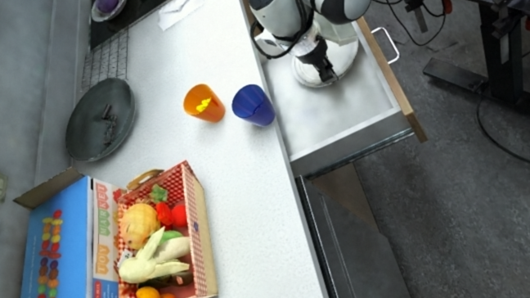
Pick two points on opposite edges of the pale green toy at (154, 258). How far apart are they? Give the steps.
True size ≈ 7.3 cm
Opposite edges: (149, 239), (159, 276)
Size in pixels = √((159 − 149)² + (276 − 239)²) = 38 px
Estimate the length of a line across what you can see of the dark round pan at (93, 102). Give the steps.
True size ≈ 25.7 cm
Opposite edges: (75, 159), (126, 82)
Size in pixels = √((126 − 75)² + (159 − 82)²) = 92 px
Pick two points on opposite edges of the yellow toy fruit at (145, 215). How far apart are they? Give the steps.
True size ≈ 12.9 cm
Opposite edges: (127, 244), (162, 188)
Size in pixels = √((162 − 127)² + (244 − 188)²) = 66 px
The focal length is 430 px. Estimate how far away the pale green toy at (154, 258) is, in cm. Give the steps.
Distance = focal length × true size / size in pixels = 430 × 7.3 / 38 = 82.6 cm
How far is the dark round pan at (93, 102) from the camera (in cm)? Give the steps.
Distance = focal length × true size / size in pixels = 430 × 25.7 / 92 = 120.1 cm
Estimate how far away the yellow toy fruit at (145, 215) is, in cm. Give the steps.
Distance = focal length × true size / size in pixels = 430 × 12.9 / 66 = 84.0 cm
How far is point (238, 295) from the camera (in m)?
0.80
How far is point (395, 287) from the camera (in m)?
1.20
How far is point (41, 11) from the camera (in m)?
1.45
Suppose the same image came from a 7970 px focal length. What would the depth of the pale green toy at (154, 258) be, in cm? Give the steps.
Distance = focal length × true size / size in pixels = 7970 × 7.3 / 38 = 1531.1 cm
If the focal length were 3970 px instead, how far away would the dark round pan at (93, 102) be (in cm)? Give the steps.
Distance = focal length × true size / size in pixels = 3970 × 25.7 / 92 = 1109.0 cm
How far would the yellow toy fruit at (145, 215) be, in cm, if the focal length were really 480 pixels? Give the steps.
Distance = focal length × true size / size in pixels = 480 × 12.9 / 66 = 93.8 cm
